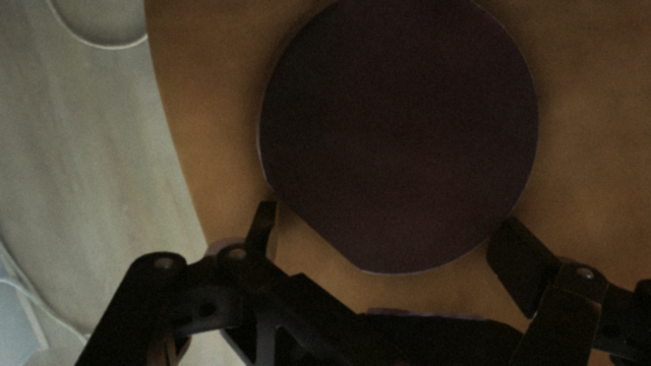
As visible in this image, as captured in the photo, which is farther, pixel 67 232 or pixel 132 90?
pixel 67 232

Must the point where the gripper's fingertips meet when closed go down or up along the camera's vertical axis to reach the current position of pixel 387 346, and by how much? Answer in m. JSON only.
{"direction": "down", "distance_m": 0.017}

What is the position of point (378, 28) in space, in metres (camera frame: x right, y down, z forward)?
(0.016, -0.047, 0.120)

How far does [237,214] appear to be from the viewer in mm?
159

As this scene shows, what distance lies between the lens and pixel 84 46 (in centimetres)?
70.3

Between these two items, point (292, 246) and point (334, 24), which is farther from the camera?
point (292, 246)

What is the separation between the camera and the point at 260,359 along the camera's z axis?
98 mm

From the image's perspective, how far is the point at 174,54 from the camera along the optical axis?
0.459ft

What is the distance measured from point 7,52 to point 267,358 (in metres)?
0.868

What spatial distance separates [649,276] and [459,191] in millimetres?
118

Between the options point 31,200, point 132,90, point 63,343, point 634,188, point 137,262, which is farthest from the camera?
point 63,343

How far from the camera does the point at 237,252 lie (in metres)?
0.109

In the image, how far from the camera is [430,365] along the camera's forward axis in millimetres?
82

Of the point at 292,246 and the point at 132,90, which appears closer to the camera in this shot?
the point at 292,246

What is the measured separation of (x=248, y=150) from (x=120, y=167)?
741 mm

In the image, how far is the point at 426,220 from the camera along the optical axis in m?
0.143

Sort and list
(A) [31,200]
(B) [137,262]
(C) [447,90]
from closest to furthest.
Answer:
(B) [137,262] < (C) [447,90] < (A) [31,200]

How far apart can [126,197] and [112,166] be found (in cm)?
7.0

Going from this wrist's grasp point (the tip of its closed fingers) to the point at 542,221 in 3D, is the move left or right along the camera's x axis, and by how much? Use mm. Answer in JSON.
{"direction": "right", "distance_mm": 67}

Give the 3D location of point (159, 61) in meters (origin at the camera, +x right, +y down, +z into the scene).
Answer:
(-0.059, -0.043, 0.140)

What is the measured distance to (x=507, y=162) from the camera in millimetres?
136

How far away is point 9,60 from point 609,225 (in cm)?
90.8

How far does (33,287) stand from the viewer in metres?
0.888

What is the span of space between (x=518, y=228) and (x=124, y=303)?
128 millimetres

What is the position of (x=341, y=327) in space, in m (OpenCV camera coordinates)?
(0.003, 0.029, 0.080)

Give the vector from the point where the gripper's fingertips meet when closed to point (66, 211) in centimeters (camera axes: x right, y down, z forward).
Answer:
(-55.9, 4.6, 65.0)

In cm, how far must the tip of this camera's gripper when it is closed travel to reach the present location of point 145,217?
76.8
